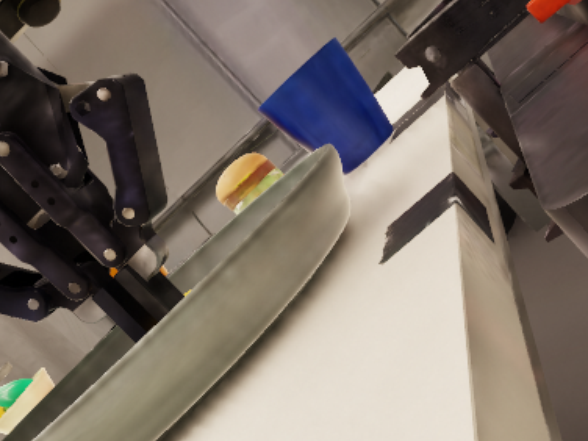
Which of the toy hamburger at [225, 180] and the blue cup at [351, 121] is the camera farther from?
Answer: the toy hamburger
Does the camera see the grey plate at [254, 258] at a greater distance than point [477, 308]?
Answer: yes
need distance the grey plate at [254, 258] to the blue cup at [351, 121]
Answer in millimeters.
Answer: 279 mm
